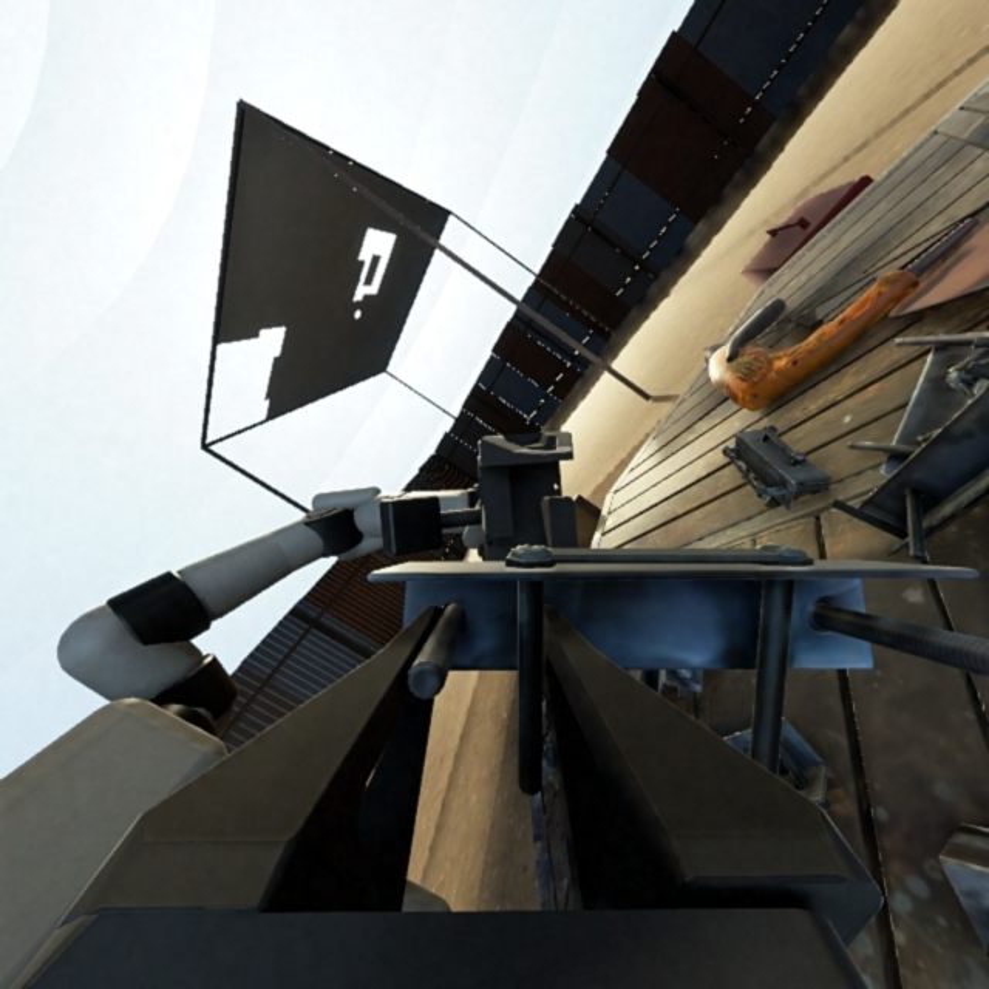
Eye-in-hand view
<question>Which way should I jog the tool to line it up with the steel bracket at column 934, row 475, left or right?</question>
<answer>right</answer>
